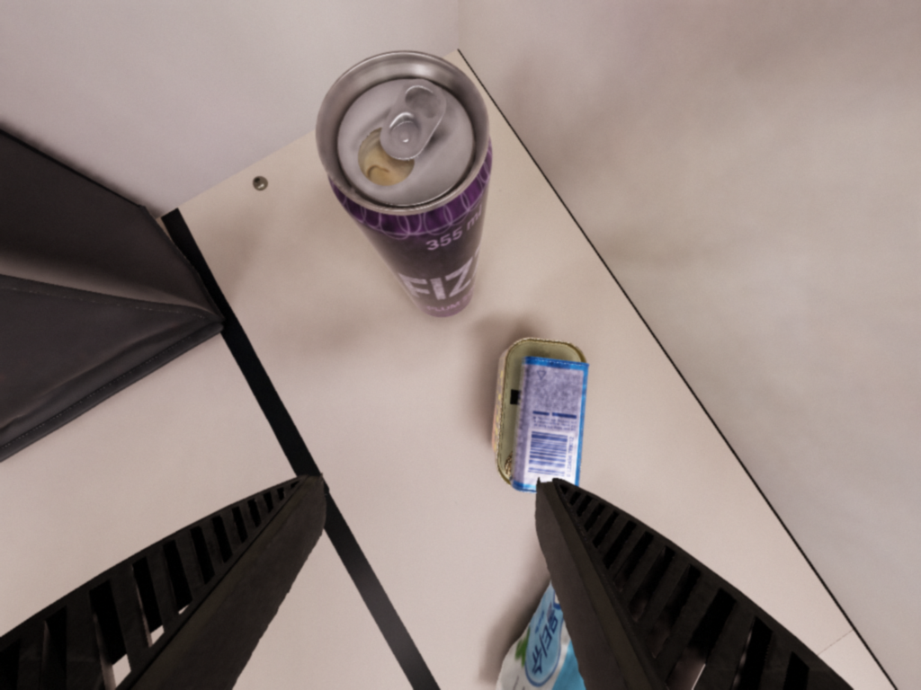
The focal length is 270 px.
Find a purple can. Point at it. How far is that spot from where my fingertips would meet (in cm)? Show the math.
Where the fingertips would meet: at (430, 502), depth: about 9.8 cm
Purple can: at (418, 170), depth: about 8.3 cm
Forward = object depth - fingertip depth = 8.3 - 9.8 = -1.5 cm
Right of the fingertips: about -0.2 cm
Down from the fingertips: about -11.2 cm
Straight-line distance = sqrt(forward^2 + right^2 + down^2) = sqrt((-1.5)^2 + (-0.2)^2 + (-11.2)^2) = 11.3 cm
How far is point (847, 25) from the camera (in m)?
0.083
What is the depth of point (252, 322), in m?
0.235
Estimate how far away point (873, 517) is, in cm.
15.4
